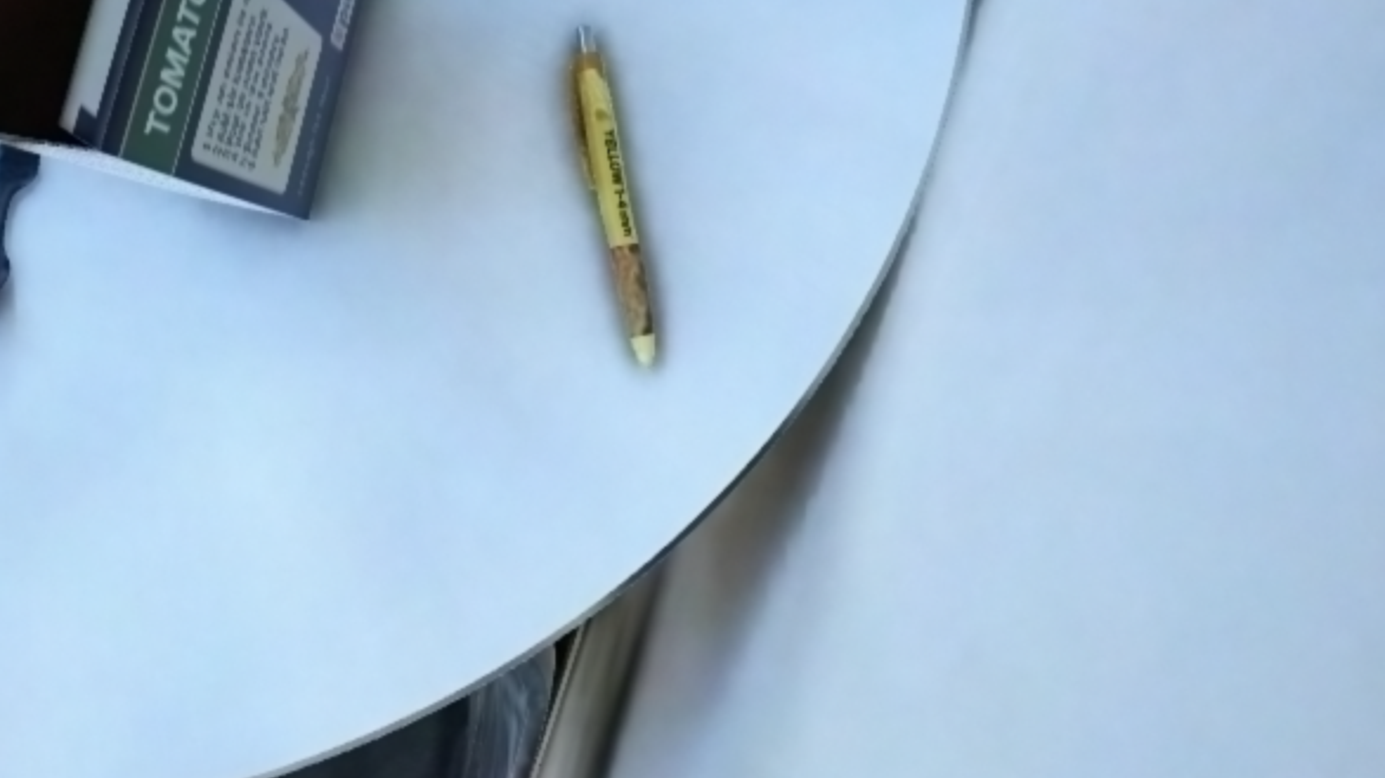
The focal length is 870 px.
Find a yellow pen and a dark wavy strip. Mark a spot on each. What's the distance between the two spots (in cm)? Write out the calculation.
Yellow pen: at (620, 232), depth: about 33.4 cm
Dark wavy strip: at (22, 169), depth: about 31.2 cm
Gap across the image: about 21.4 cm
Depth gap = 33.4 - 31.2 = 2.2 cm
Distance = sqrt(gap across the image^2 + depth gap^2) = sqrt(21.4^2 + 2.2^2) = 21.5 cm
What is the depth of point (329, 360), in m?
0.328
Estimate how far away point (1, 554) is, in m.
0.309
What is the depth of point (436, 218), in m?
0.335
